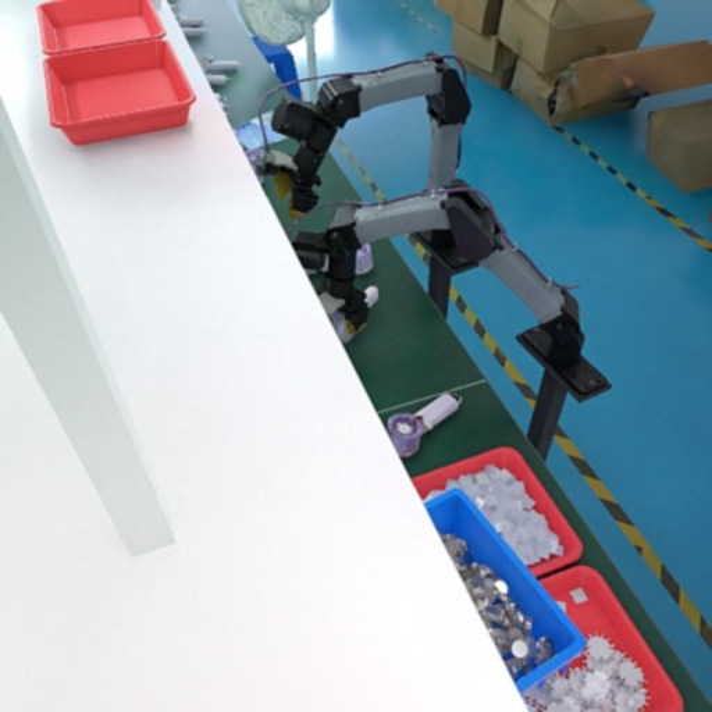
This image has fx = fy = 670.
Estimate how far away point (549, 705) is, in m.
0.921
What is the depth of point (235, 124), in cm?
221.3
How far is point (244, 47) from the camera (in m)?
2.661
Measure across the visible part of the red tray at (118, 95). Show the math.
True span ~ 24.1 cm
Edges: (47, 103), (187, 80)
Span in pixels = sqrt((187 - 47)**2 + (103 - 80)**2) = 142 px
